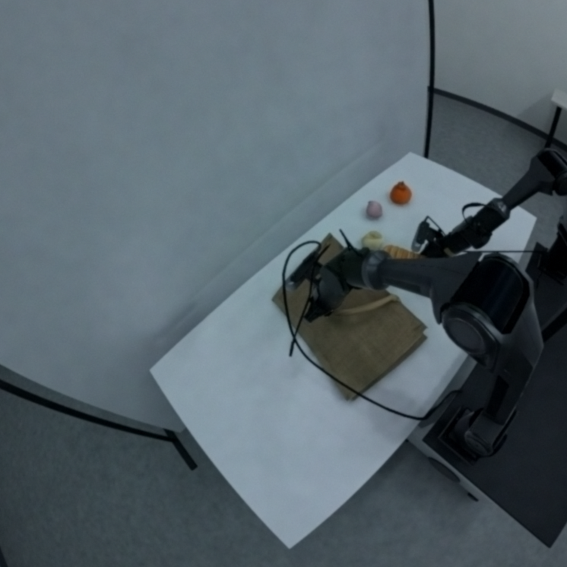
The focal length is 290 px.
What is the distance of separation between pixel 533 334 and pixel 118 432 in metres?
1.983

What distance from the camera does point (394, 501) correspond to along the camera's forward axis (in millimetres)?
1015

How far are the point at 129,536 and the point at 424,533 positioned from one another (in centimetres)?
159.1

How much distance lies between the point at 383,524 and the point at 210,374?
3.545 feet

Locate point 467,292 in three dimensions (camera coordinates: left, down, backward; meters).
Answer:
(-0.173, 0.005, -0.241)

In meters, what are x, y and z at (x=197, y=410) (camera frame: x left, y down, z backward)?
(0.237, 0.345, -0.726)

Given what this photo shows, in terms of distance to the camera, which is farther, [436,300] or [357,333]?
[357,333]

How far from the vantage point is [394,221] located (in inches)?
37.77

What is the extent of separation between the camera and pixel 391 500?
3.349ft

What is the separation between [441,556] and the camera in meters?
0.784

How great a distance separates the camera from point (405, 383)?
65.8cm

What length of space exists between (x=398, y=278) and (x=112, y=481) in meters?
1.925

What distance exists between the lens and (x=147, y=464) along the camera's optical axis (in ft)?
4.333

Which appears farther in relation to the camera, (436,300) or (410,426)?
(410,426)

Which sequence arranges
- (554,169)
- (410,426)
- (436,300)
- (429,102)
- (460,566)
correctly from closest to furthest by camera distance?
(436,300) → (554,169) → (410,426) → (460,566) → (429,102)

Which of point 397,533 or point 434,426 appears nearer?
point 434,426

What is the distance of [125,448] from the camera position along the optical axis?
139.4cm

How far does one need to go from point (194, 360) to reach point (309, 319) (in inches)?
16.33

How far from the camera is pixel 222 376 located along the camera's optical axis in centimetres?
77.1

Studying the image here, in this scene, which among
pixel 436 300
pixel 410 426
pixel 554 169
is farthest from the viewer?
pixel 410 426

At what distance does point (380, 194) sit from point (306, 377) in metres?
0.732

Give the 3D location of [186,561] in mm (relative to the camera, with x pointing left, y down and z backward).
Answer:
(503, 1424, -969)

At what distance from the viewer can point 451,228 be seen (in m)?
0.896
